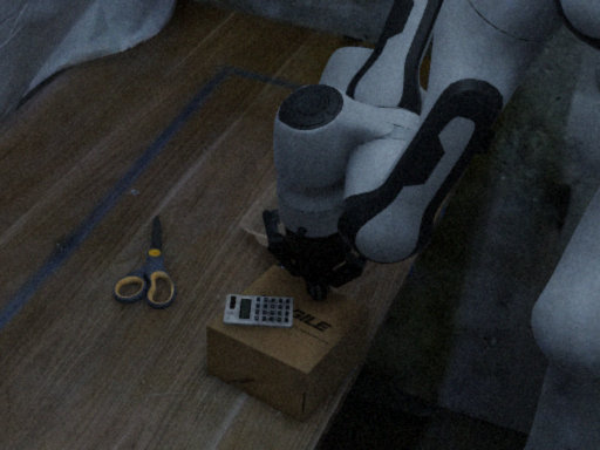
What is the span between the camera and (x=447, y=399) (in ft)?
8.930

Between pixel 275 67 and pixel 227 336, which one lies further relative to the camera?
pixel 275 67

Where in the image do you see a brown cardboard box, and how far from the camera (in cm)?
[251,362], 147.8 cm

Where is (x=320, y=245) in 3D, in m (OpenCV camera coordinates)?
(0.024, 0.024, 1.400)

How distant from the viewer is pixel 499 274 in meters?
2.483

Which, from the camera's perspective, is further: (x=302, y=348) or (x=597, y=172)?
(x=597, y=172)

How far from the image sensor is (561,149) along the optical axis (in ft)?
7.460

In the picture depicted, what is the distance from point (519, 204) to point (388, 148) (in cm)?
116.1

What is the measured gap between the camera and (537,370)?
258.1cm

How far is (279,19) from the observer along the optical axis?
2.353 metres

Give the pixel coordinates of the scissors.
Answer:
(152, 270)

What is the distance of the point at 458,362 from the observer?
2.651 metres

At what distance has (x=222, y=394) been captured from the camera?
151.3 centimetres

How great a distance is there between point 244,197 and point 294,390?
481mm

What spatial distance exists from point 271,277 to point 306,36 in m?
0.858

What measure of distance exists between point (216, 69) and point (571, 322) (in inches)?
48.18

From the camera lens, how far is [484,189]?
238.6cm

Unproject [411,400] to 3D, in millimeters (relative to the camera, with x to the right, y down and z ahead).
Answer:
(255, 399, 2711)

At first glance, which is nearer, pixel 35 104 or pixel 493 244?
pixel 35 104

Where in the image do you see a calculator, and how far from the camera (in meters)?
(254, 309), 1.506 meters
